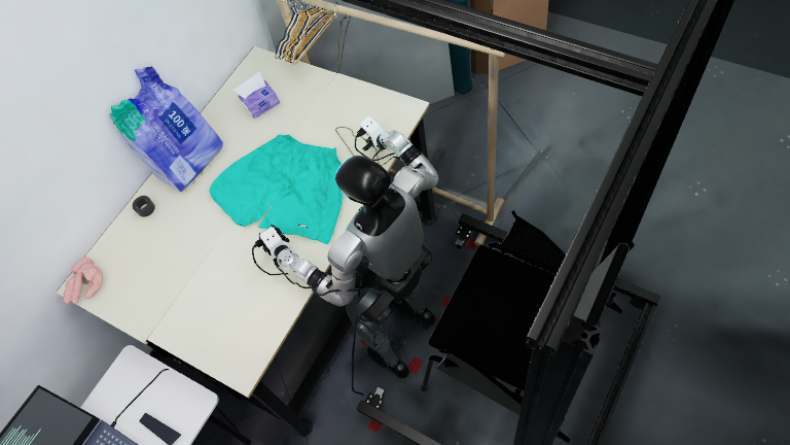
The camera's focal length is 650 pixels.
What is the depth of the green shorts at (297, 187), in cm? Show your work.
Actual size ~ 44.5 cm
Edge pixels: (222, 172), (342, 196)
Apparent size = sqrt((342 - 222)**2 + (196 - 172)**2) = 122 px
Depth = focal length * actual size / apparent size = 650 * 44.5 / 122 = 237.1 cm
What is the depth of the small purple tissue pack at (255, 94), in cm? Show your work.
Actual size ~ 13.2 cm
Edge pixels: (246, 80), (267, 110)
Apparent size = sqrt((267 - 246)**2 + (110 - 80)**2) = 37 px
Depth = focal length * actual size / apparent size = 650 * 13.2 / 37 = 231.9 cm
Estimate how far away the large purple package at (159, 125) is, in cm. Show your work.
Actual size ~ 32.6 cm
Edge pixels: (134, 99), (202, 170)
Apparent size = sqrt((202 - 134)**2 + (170 - 99)**2) = 98 px
Depth = focal length * actual size / apparent size = 650 * 32.6 / 98 = 216.2 cm
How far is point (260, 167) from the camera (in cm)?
231.1
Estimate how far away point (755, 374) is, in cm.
253.0
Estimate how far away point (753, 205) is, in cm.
287.9
